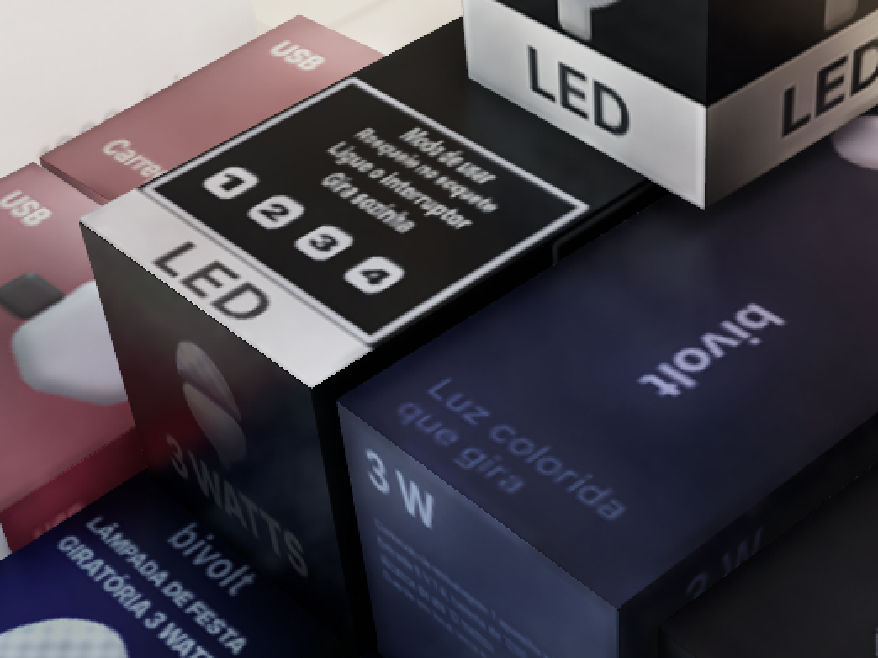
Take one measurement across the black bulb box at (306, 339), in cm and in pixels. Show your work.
True span ≈ 11.4 cm
Endpoints: (172, 498), (507, 101)
Span in pixels = sqrt((507 - 172)^2 + (498 - 101)^2) = 519 px
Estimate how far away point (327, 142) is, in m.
0.374
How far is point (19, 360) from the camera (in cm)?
42.6
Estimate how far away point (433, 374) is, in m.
0.324
